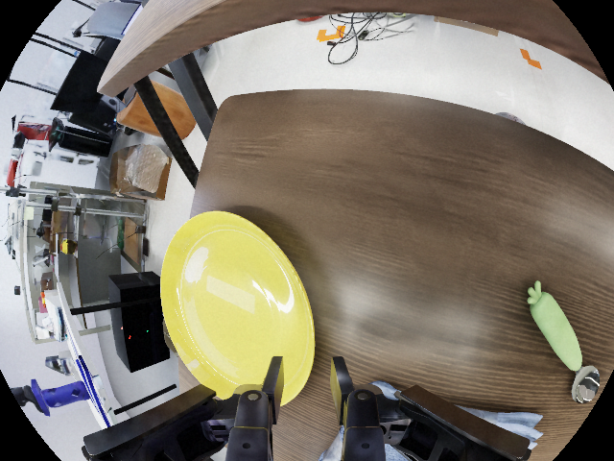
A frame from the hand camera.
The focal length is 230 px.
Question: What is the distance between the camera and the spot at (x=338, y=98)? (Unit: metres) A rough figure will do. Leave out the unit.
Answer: 0.16

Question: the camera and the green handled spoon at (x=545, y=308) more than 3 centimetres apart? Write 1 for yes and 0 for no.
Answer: 1

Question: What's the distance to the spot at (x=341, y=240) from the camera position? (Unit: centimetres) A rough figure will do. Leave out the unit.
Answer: 16

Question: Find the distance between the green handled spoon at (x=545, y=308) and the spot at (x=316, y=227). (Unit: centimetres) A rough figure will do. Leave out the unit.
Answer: 17

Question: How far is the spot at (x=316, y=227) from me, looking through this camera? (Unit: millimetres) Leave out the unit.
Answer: 167

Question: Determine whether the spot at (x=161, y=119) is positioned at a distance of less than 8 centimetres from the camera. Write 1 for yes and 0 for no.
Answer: 0

